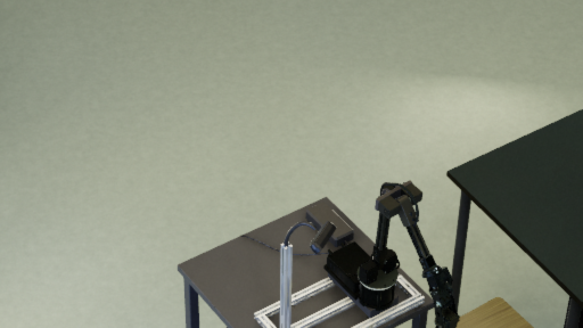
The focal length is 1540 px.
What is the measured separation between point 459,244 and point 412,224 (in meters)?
0.997

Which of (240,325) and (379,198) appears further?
(240,325)

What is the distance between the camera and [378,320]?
3767 mm

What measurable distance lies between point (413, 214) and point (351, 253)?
370mm

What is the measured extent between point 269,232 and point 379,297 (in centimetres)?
42.6

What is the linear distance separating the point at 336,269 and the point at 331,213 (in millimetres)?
253

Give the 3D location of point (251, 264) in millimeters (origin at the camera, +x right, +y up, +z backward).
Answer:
(-103, -258, -3938)

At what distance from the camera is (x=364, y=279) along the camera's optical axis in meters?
3.706

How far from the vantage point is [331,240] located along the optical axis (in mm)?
3985

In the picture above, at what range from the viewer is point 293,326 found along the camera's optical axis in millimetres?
3754

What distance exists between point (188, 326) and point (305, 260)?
374 millimetres

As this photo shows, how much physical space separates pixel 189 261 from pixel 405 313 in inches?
22.53

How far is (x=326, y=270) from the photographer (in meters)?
3.864

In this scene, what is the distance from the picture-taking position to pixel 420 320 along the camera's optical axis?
388.2cm

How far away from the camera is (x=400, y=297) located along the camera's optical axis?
385.8 centimetres

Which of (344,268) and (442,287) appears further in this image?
(344,268)

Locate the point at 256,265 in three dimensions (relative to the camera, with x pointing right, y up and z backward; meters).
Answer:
(-0.089, -0.260, -3.936)

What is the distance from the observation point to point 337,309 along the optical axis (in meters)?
3.800

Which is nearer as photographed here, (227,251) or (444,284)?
(444,284)

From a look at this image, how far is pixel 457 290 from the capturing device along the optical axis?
181.88 inches

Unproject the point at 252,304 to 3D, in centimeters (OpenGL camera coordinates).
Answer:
(-9.8, -35.0, -383.3)
